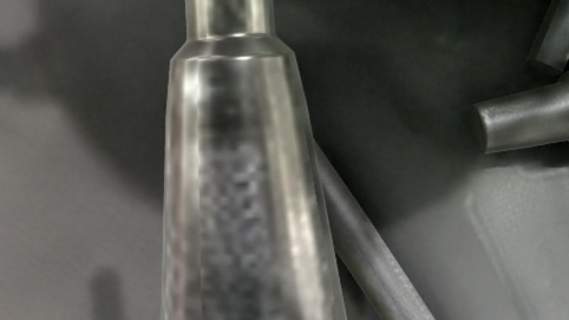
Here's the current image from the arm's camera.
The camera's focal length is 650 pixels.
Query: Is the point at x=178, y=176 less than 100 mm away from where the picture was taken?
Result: Yes
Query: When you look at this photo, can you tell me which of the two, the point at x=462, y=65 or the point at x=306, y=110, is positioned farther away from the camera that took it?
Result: The point at x=462, y=65
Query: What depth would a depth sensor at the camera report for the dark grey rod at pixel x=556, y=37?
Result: 222 mm
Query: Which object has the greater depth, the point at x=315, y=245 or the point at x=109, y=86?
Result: The point at x=109, y=86
